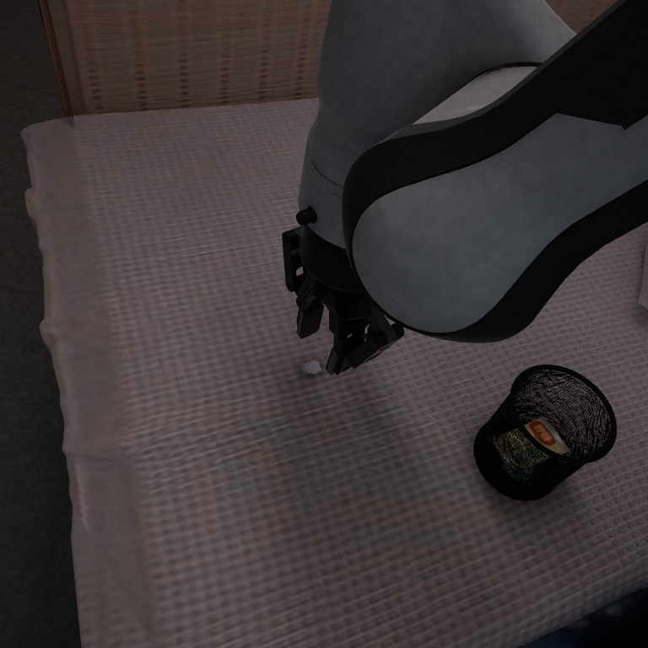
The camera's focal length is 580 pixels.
The black mesh pen holder located at (541, 487) — depth?
A. 50.5 cm
B. 107.1 cm
A. 50.5 cm
The spot at pixel (361, 200) — depth?
A. 23.6 cm
B. 13.3 cm
C. 7.5 cm
A. 23.6 cm
The spot at pixel (459, 213) — depth?
A. 20.9 cm
B. 42.8 cm
A. 20.9 cm
The spot at pixel (407, 174) — depth?
A. 21.8 cm
B. 11.4 cm
A. 21.8 cm
The spot at pixel (364, 131) — depth?
A. 15.4 cm
B. 31.2 cm
C. 7.6 cm
D. 63.3 cm
B. 31.2 cm
